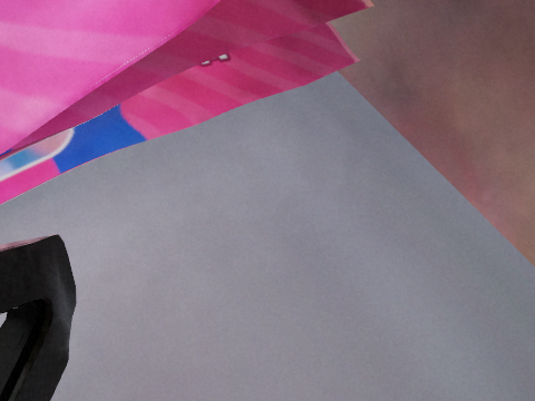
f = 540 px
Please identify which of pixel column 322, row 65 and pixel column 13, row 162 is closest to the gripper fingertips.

pixel column 13, row 162

